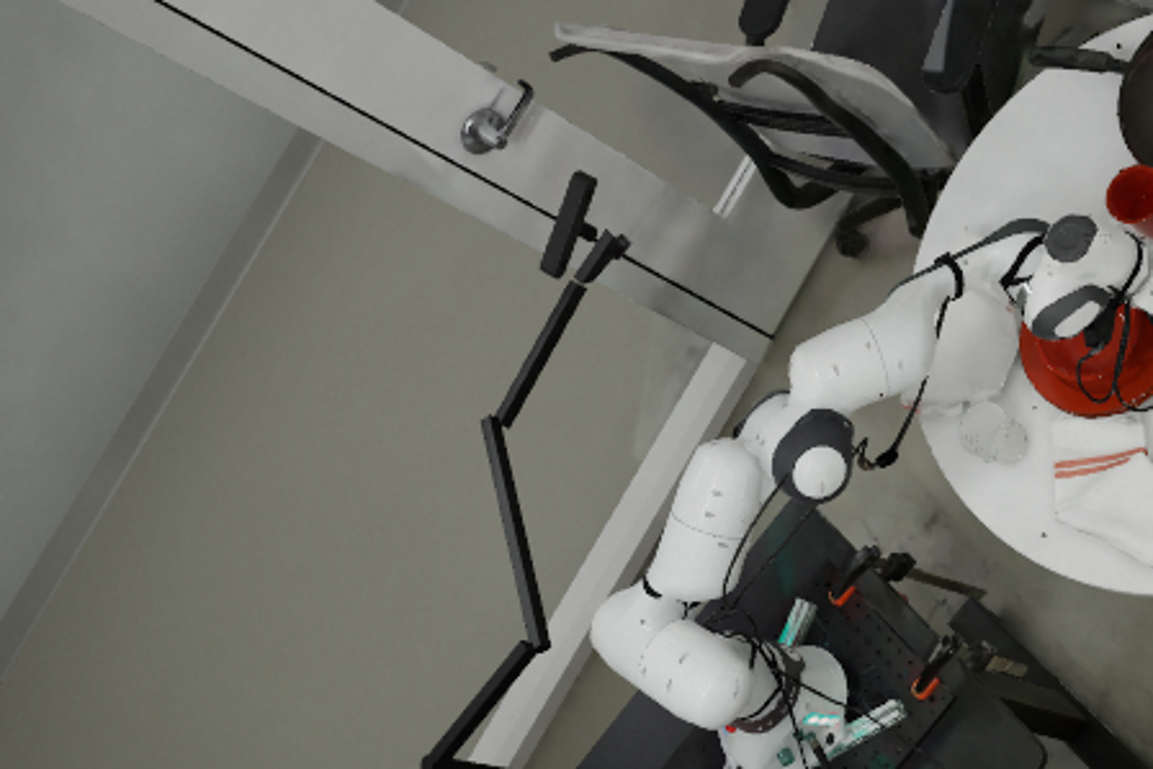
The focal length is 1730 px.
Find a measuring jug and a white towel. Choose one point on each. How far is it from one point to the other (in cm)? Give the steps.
Measuring jug: at (976, 438), depth ≈ 258.6 cm
White towel: at (1141, 502), depth ≈ 242.8 cm
Offset across the image ≈ 22.9 cm
Depth offset = 258.6 − 242.8 = 15.8 cm
Straight-line distance = √(offset across the image² + depth offset²) = √(22.9² + 15.8²) = 27.8 cm
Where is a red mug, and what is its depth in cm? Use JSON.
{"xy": [1128, 196], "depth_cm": 260.2}
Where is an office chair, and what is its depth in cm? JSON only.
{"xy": [881, 93], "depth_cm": 289.8}
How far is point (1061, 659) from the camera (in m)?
3.232
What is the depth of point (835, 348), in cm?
220.3
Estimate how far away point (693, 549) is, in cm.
219.4
